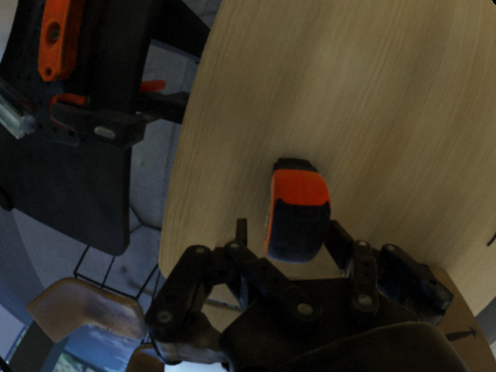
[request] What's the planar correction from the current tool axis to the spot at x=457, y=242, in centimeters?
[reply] 30.7 cm right, 5.8 cm down.
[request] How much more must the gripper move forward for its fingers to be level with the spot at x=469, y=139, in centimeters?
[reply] 2.3 cm.
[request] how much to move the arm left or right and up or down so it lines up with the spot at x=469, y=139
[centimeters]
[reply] 24.0 cm right, 9.6 cm up.
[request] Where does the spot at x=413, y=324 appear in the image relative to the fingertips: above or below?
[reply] Below.
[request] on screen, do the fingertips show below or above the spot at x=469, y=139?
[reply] Below.
